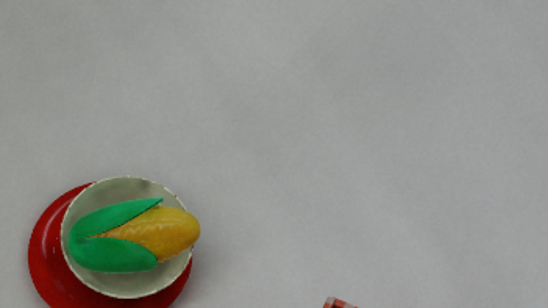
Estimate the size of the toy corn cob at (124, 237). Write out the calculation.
Real span ≈ 7.9 cm
Edge pixels: (67, 247), (199, 225)
Apparent span = √((199 − 67)² + (247 − 225)²) = 134 px
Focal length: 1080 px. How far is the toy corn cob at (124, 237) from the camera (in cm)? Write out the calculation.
Distance = focal length × real span / apparent span = 1080 × 7.9 / 134 = 63.7 cm
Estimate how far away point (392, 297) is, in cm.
70.0
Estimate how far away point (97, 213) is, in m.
0.639
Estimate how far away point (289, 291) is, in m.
0.692
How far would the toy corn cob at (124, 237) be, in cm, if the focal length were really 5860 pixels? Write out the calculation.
Distance = focal length × real span / apparent span = 5860 × 7.9 / 134 = 345.5 cm
